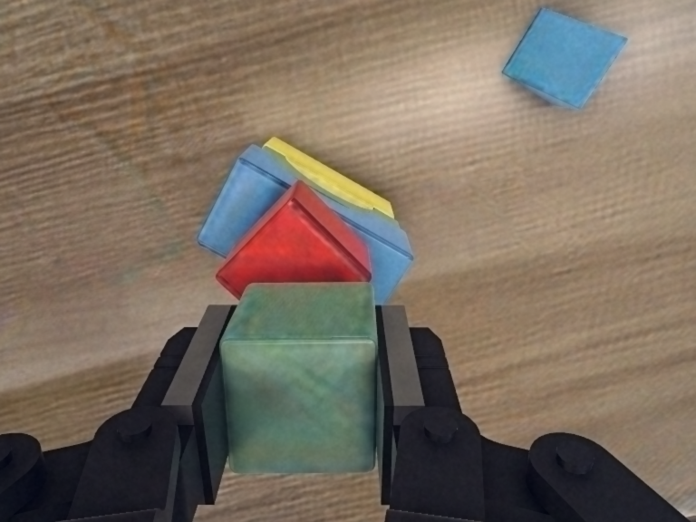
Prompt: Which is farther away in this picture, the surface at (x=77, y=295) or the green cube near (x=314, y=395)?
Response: The surface at (x=77, y=295)

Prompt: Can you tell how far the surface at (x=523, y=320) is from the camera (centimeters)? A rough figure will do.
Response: About 28cm

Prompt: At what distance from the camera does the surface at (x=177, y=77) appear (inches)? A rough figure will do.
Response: About 10in

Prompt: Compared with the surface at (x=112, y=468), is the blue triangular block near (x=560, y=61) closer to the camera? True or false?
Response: False

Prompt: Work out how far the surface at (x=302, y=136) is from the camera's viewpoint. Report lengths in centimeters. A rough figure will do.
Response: About 25cm

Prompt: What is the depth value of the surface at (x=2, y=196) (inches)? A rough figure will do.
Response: About 10in

